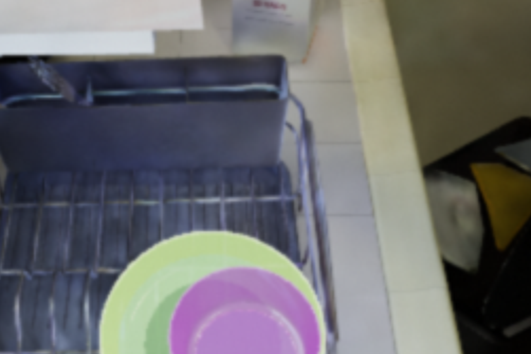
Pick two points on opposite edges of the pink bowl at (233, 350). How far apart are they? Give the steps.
Real size ≈ 12.1 cm
Edges: (169, 331), (321, 331)
Apparent size = 321 - 169 = 152 px
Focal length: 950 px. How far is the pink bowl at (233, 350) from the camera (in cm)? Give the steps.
Distance from the camera = focal length × real size / apparent size = 950 × 12.1 / 152 = 75.6 cm
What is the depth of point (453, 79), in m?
1.849
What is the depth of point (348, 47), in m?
1.190
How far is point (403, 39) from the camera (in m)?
1.789
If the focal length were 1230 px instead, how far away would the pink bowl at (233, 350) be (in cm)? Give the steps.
Distance from the camera = focal length × real size / apparent size = 1230 × 12.1 / 152 = 97.9 cm
